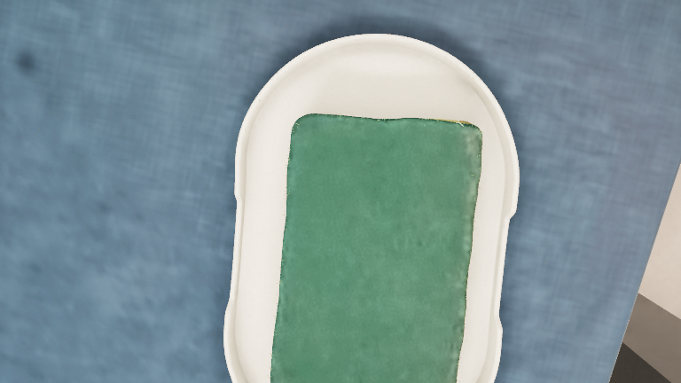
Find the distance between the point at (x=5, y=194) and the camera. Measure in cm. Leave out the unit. 30.0
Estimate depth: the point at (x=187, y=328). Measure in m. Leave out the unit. 0.308
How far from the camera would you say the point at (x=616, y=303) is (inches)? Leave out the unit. 12.2
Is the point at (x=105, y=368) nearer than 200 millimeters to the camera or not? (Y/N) N
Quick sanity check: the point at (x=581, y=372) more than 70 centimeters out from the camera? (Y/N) N
